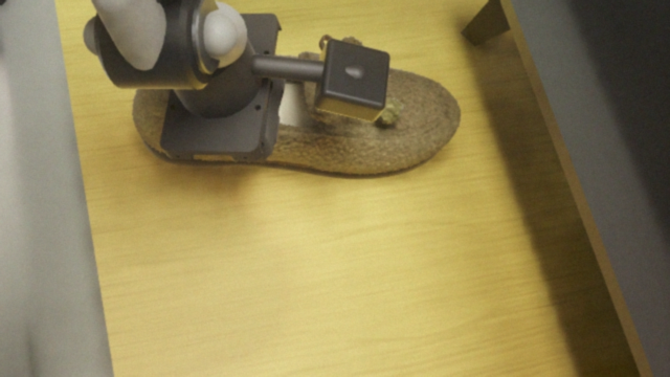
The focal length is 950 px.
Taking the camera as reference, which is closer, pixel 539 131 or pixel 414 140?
pixel 414 140

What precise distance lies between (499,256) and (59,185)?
96.3 cm

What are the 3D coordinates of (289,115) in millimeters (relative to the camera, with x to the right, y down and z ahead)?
(-35, -56, 730)

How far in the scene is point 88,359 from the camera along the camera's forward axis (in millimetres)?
1393

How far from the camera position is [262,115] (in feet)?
1.966

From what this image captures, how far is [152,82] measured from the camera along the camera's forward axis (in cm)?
50.6

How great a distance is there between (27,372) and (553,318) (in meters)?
0.910

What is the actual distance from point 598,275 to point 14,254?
993mm

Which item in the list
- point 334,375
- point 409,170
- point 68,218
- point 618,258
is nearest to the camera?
point 618,258

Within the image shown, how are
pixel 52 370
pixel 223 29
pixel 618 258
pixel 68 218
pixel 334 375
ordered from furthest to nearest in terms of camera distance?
pixel 68 218 → pixel 52 370 → pixel 334 375 → pixel 618 258 → pixel 223 29

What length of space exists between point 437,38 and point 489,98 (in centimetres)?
7.1

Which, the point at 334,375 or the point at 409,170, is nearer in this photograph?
the point at 334,375

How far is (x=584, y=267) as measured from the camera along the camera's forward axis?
29.05 inches

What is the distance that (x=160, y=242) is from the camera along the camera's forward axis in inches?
27.48

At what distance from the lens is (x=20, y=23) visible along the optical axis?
163.8 cm

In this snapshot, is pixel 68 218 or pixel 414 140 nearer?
pixel 414 140

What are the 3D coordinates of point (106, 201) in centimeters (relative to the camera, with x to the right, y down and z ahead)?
(-16.9, 1.0, 70.7)

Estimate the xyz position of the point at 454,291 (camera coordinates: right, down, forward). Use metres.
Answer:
(0.090, 0.077, 0.713)

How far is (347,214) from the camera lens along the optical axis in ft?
2.395

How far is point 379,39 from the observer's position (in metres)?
0.809

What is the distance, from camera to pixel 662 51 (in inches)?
26.75

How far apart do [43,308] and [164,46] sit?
1024 millimetres

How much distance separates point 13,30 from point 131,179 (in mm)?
1028
